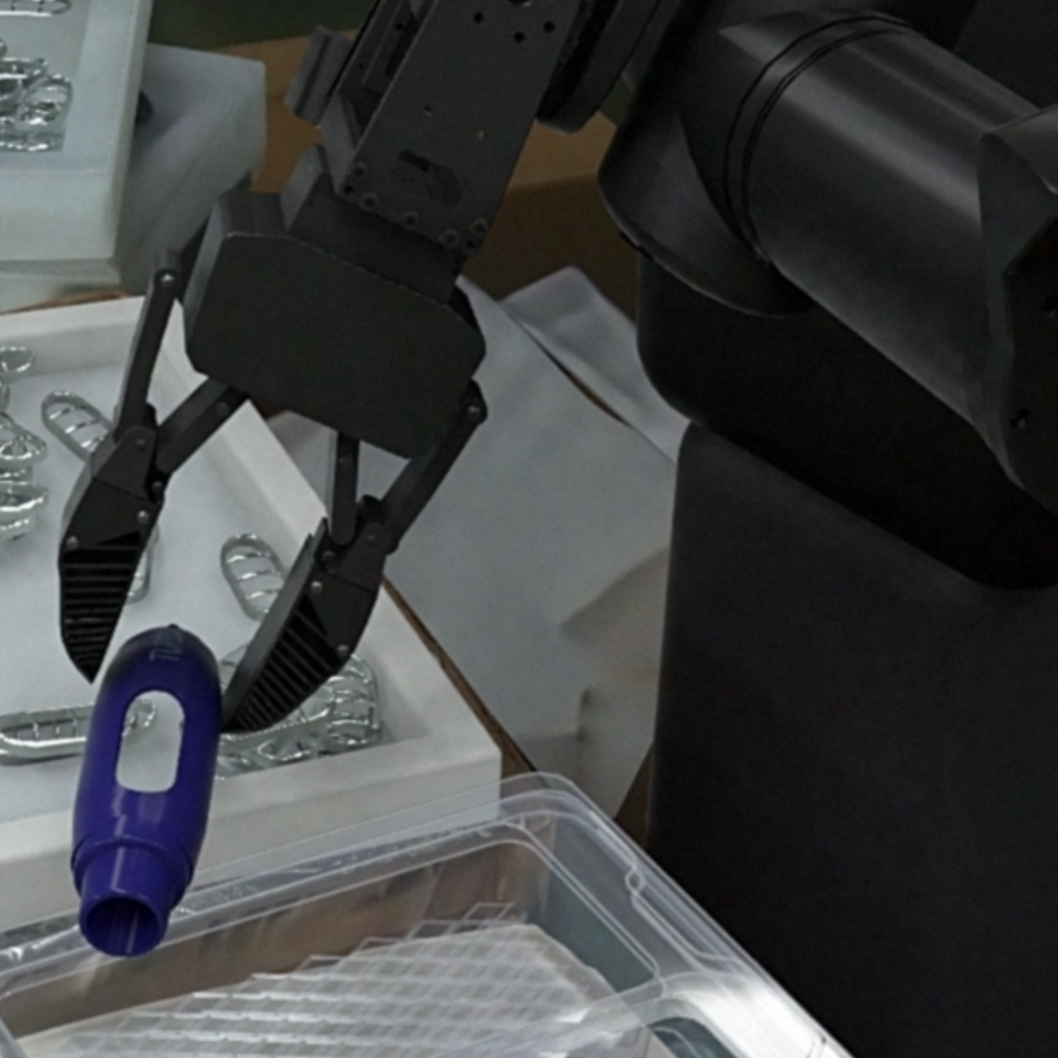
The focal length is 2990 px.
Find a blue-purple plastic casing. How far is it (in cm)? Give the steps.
Location: (140, 862)
Endpoints: (79, 780), (209, 800)
Span in pixels = √((209 − 79)² + (800 − 780)²) = 132 px
Real span ≈ 3.7 cm
Distance = focal length × real span / span in pixels = 2990 × 3.7 / 132 = 83.8 cm
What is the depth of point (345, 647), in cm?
89.5
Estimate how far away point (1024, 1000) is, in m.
1.321
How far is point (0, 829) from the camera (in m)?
0.930
